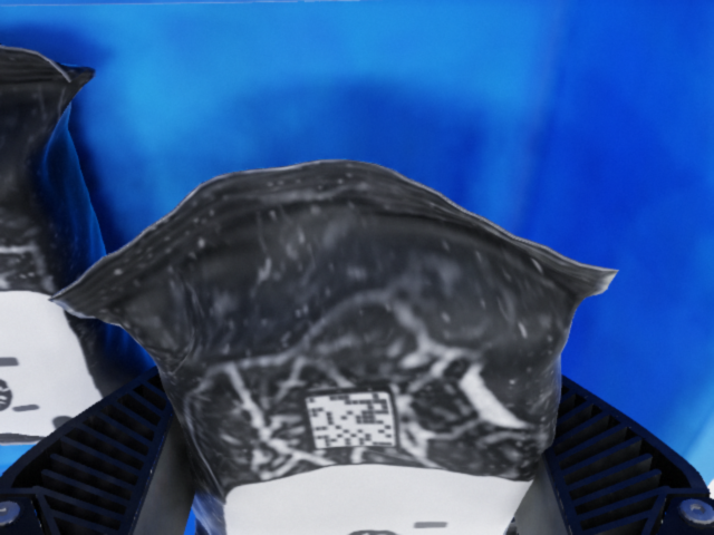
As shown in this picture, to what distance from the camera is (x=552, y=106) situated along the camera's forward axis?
168 mm

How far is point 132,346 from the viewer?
185 millimetres

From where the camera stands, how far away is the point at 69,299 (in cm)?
11.5

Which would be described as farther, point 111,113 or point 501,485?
point 111,113

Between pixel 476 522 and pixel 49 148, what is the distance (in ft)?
0.35

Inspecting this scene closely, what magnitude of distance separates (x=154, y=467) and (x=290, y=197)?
5.1 centimetres

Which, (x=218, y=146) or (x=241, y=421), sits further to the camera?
(x=218, y=146)

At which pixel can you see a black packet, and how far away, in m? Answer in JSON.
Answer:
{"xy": [372, 305], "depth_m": 0.120}

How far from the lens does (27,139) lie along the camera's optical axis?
0.444ft

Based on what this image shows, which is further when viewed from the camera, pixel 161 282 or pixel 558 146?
pixel 558 146

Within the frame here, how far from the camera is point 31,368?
17.1cm

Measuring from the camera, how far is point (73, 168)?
15.3 centimetres

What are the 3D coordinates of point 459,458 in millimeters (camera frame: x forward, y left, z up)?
(132, -17, -32)

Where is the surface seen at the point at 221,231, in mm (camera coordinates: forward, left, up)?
(120, 21, 6)

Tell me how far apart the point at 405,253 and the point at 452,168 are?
6.7 centimetres

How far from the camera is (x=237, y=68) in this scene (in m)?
0.16

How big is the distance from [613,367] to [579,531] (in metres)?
0.06

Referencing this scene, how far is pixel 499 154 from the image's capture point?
18.1 cm
